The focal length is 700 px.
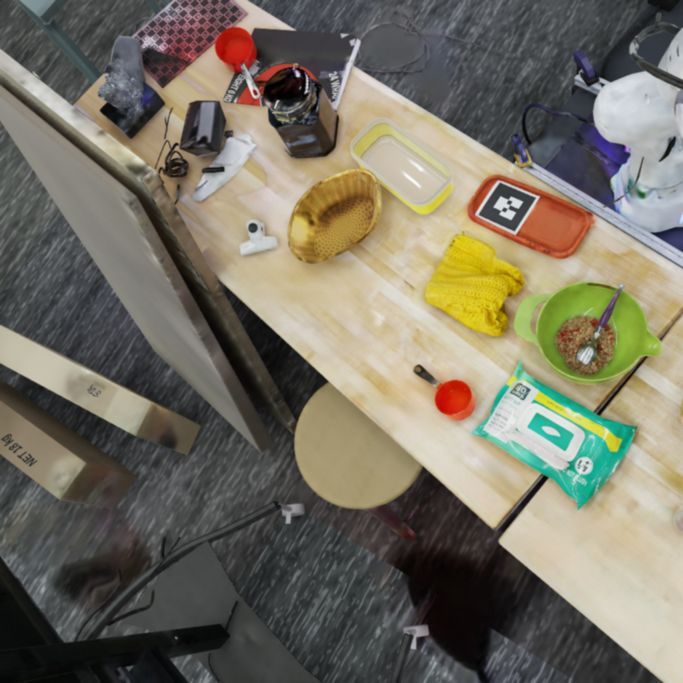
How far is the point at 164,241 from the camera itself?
1537 mm

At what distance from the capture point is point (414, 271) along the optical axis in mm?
1465

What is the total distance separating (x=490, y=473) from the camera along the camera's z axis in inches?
50.96

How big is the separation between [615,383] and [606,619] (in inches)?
15.95

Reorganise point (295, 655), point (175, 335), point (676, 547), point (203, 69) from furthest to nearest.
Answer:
point (295, 655) → point (175, 335) → point (203, 69) → point (676, 547)

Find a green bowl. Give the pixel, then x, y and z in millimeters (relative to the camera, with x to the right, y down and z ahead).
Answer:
(623, 313), at (515, -50, 1284)

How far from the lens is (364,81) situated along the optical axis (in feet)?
5.43

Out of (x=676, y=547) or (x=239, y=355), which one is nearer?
(x=676, y=547)

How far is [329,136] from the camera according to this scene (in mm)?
1578

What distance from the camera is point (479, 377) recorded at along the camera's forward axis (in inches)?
53.43

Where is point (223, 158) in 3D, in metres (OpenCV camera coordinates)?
(-0.282, -0.438, 1.688)

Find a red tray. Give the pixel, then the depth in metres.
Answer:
(523, 209), 1.438 metres

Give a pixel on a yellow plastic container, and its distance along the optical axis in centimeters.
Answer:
(409, 160), 155.1 centimeters

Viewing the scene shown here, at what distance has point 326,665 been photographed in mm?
2188

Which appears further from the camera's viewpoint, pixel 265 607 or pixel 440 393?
pixel 265 607

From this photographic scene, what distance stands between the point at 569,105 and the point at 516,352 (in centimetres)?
64.0

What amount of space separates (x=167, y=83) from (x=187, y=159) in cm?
25.1

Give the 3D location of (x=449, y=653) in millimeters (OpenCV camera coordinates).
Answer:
(322, 933, 2103)

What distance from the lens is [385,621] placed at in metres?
2.18

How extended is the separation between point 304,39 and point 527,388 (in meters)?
1.04
